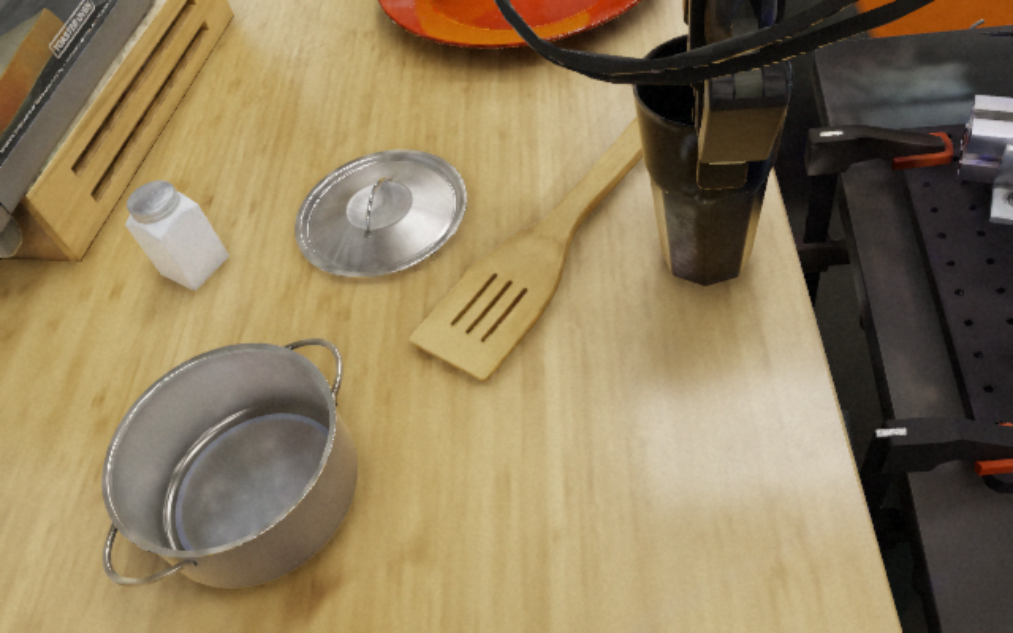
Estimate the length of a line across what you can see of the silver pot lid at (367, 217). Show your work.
Actual size ≈ 12.1 cm
Endpoints: (296, 242), (465, 185)
Size in pixels = √((465 - 296)² + (242 - 185)²) = 178 px
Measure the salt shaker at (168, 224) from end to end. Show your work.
Actual size ≈ 7.3 cm
Endpoints: (141, 186), (207, 278)
Size in pixels = √((207 - 141)² + (278 - 186)²) = 113 px
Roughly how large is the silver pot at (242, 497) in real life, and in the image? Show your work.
Actual size ≈ 12.6 cm
Endpoints: (103, 467), (357, 461)
Size in pixels = √((357 - 103)² + (467 - 461)²) = 254 px
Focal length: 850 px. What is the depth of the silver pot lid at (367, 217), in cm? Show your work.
Depth = focal length × actual size / size in pixels = 850 × 12.1 / 178 = 57.8 cm
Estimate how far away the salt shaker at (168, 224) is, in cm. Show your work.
Depth = focal length × actual size / size in pixels = 850 × 7.3 / 113 = 54.9 cm
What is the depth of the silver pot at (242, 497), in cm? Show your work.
Depth = focal length × actual size / size in pixels = 850 × 12.6 / 254 = 42.2 cm
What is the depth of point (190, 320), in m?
0.557
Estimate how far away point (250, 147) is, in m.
0.658
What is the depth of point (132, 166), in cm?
65.6
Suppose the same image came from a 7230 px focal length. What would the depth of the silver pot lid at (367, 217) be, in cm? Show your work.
Depth = focal length × actual size / size in pixels = 7230 × 12.1 / 178 = 491.5 cm
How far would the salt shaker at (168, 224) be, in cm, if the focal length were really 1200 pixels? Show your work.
Depth = focal length × actual size / size in pixels = 1200 × 7.3 / 113 = 77.5 cm
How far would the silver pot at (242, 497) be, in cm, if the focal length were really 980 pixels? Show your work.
Depth = focal length × actual size / size in pixels = 980 × 12.6 / 254 = 48.6 cm
